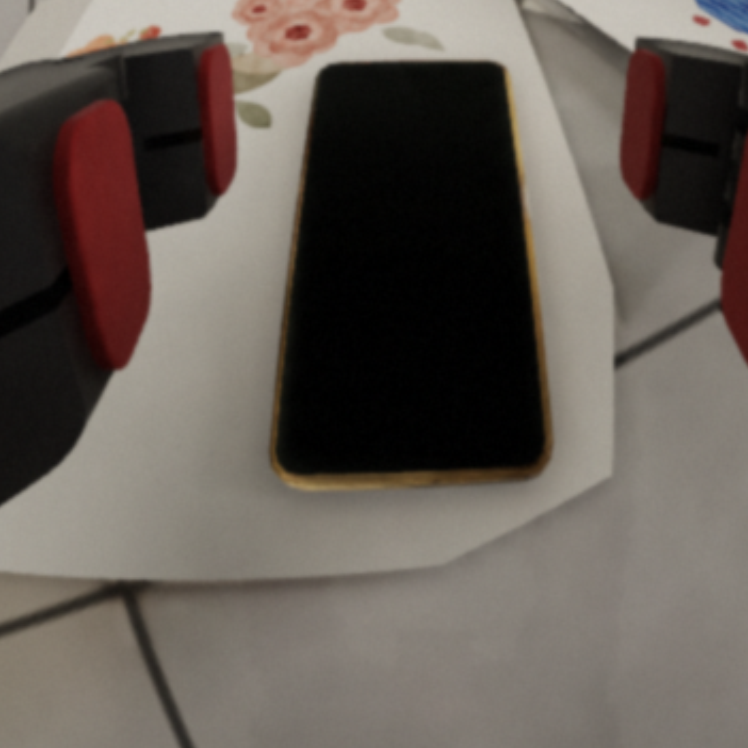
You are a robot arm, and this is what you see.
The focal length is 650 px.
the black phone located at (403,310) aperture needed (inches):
3.0
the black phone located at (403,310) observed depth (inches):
7.5
